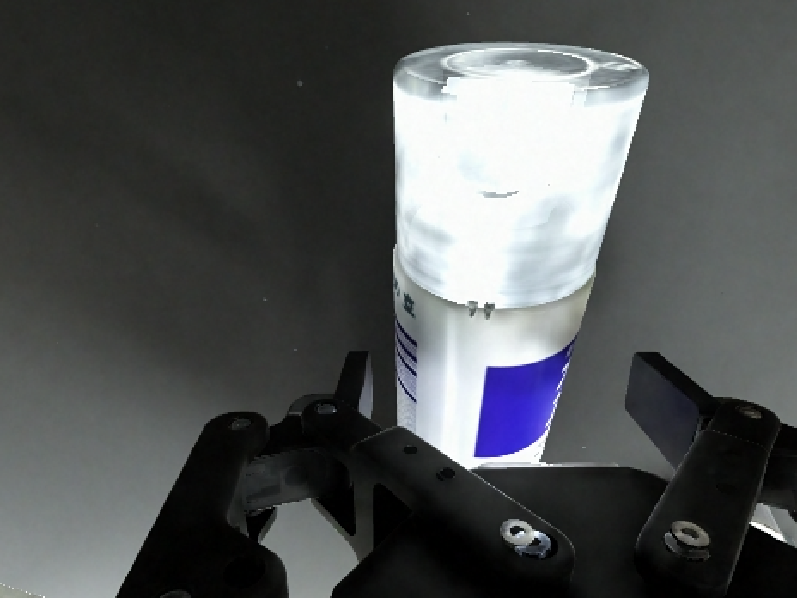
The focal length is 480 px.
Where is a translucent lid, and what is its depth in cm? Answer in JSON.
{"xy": [493, 186], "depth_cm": 11.3}
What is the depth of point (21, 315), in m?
0.204
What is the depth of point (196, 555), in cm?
7.2
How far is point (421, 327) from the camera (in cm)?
13.7
